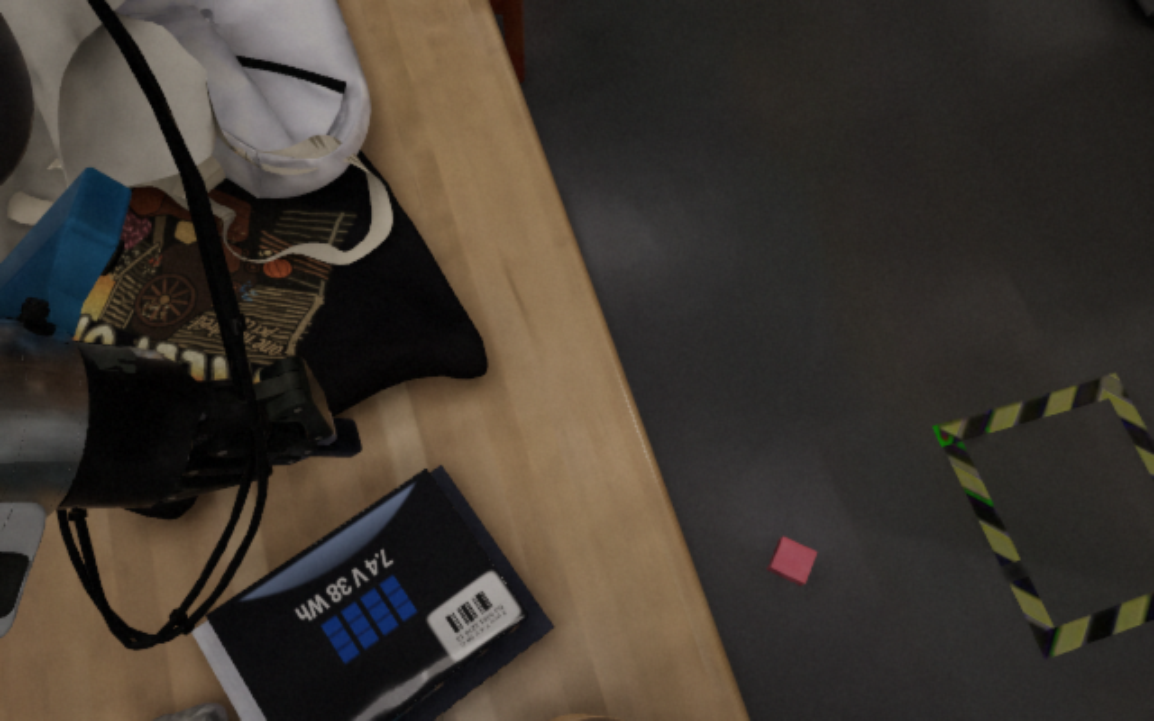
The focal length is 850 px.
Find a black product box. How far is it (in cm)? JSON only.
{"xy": [365, 595], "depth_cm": 57.6}
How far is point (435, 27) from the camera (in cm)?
83.9
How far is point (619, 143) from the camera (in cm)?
202.9
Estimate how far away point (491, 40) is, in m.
0.839
